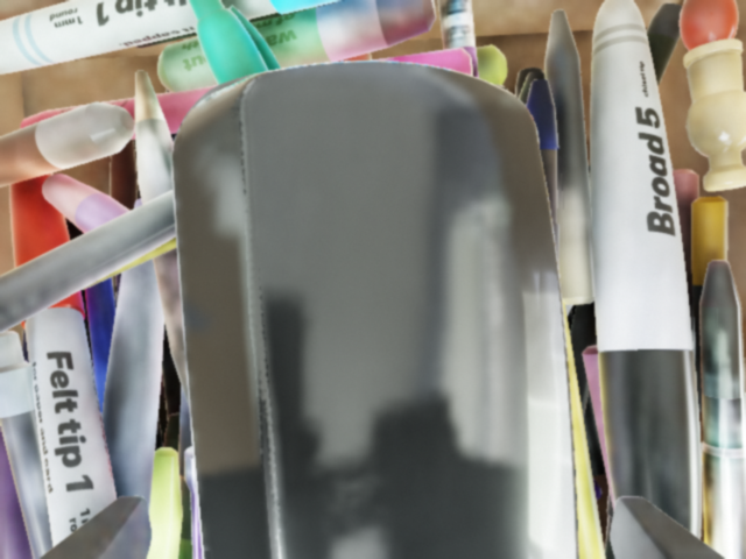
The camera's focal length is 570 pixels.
Teleop check — nudging the hand 6 cm forward, would it still be short of the stout marker @ [649, 304]? True or false?
False.
Along the line the hand is pointing, how far ahead of the fingertips does the point at [332, 48] lie, in centimeters? No need to be exact.
5 cm.
Does the direction the gripper faces take it within 4 cm of the dark grey writing implement @ [142, 231]? True or false?
False.
How far do I need to slide sideways to line up with the point at [171, 90], in centimeters? No need to be exact.
5 cm left.
